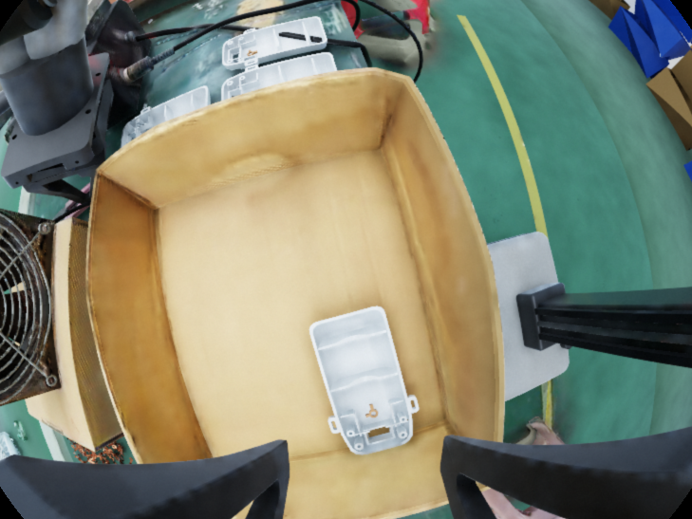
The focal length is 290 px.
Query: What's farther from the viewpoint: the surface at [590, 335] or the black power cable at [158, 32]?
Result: the surface at [590, 335]
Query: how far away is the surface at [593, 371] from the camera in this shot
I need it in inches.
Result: 33.2 inches
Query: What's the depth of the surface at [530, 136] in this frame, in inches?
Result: 38.2 inches
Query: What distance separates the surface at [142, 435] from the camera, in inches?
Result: 4.1 inches
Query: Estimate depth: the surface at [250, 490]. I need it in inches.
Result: 1.6 inches
